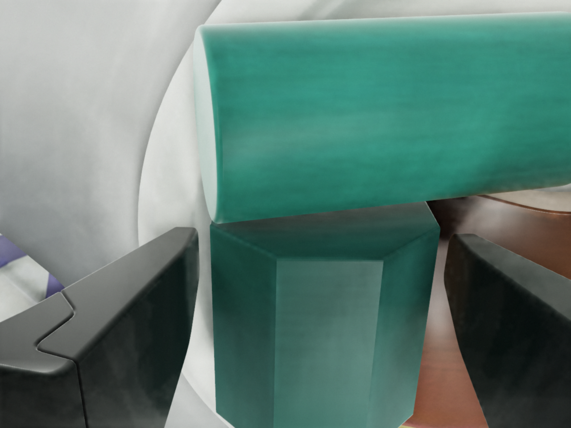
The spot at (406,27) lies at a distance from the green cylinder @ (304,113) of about 2.2 centimeters.
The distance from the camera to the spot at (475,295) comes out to 9.4 centimeters.
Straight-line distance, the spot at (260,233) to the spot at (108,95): 4.9 centimeters.
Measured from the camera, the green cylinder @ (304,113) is 7.7 centimeters away.
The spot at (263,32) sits 8.0 centimeters from the camera.
